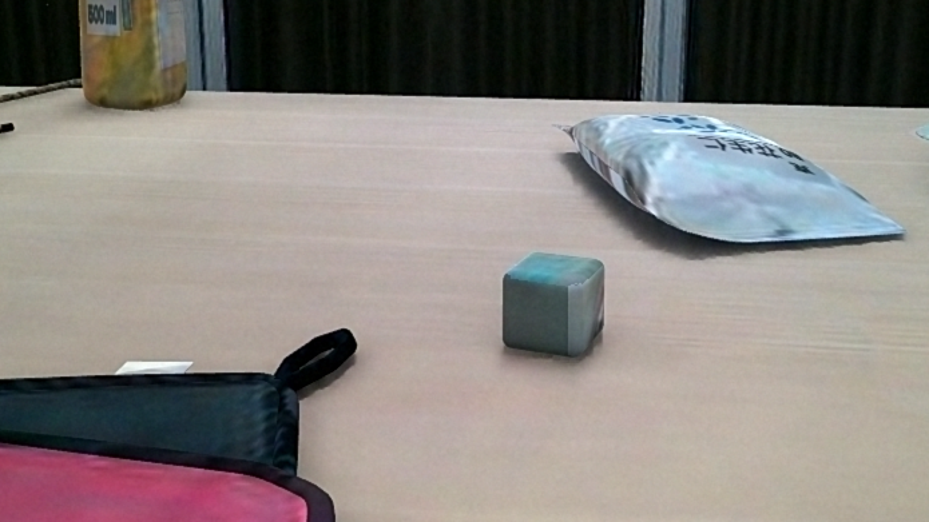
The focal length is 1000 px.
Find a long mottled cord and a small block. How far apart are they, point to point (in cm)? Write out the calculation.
Long mottled cord: pixel (24, 94), depth ~ 76.1 cm
Small block: pixel (562, 323), depth ~ 29.8 cm
Difference in the image plane ~ 38.2 cm
Depth difference = 76.1 - 29.8 = 46.3 cm
Total distance = sqrt(difference in the image plane**2 + depth difference**2) = sqrt(38.2**2 + 46.3**2) = 60.0 cm
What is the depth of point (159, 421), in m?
0.252
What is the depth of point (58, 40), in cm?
119.1
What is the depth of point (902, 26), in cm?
100.0
